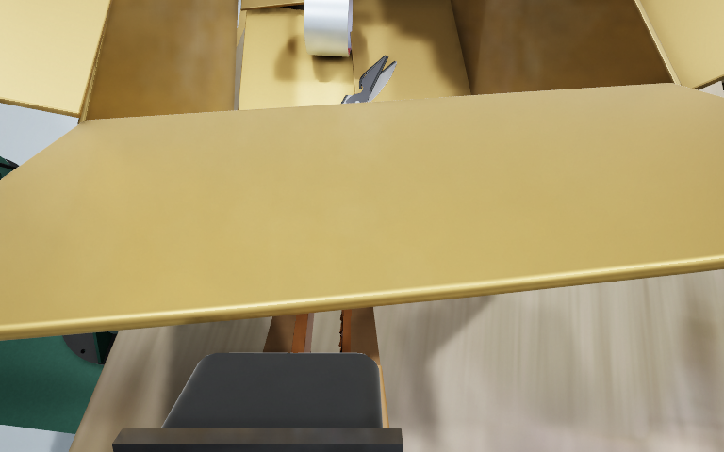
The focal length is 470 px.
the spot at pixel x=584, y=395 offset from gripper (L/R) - 20.7 cm to the right.
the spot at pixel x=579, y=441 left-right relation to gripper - Right.
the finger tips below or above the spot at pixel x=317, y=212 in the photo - Below.
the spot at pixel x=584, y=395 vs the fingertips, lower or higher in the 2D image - Lower.
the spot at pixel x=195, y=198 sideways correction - 4.0 cm to the left.
